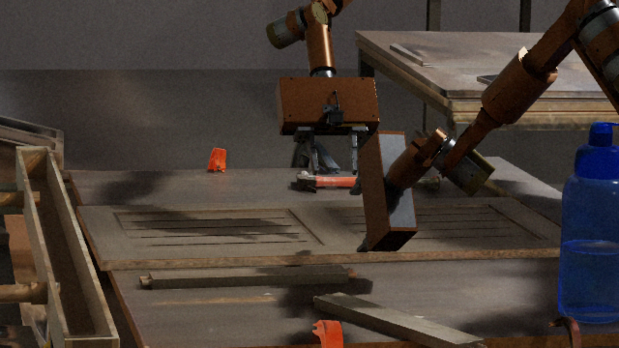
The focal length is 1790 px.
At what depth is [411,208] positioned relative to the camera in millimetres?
2540

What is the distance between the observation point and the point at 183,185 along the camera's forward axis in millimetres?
3284

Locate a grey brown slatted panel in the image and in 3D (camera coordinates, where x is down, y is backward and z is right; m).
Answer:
(215, 246), at (0.111, -2.754, -0.145)

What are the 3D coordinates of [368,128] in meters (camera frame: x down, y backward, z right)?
(-0.073, -2.854, 0.095)

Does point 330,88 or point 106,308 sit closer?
point 106,308

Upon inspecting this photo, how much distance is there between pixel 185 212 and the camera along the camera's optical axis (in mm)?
2985

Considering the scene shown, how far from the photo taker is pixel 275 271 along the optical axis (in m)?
2.58

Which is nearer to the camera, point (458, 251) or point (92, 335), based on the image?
point (92, 335)

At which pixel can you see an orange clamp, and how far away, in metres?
(331,339), 2.202 metres

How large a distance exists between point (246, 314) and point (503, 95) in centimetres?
45.5

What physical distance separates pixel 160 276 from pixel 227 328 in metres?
0.23

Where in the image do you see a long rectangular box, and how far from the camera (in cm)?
(59, 232), 297.7 cm

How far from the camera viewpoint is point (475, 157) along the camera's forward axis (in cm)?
241.1

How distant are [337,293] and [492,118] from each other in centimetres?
33.4

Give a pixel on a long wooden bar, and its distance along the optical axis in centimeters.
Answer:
(419, 329), 229.4 centimeters

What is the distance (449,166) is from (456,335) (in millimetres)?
260

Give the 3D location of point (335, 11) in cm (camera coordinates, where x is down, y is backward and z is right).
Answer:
(-27.8, -304.6, 4.4)

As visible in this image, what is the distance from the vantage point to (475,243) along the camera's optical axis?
9.161 feet

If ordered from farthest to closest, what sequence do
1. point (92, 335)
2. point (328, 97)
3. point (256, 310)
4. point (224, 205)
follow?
point (224, 205), point (328, 97), point (256, 310), point (92, 335)

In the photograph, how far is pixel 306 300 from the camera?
248.6cm

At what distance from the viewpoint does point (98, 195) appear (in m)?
3.17
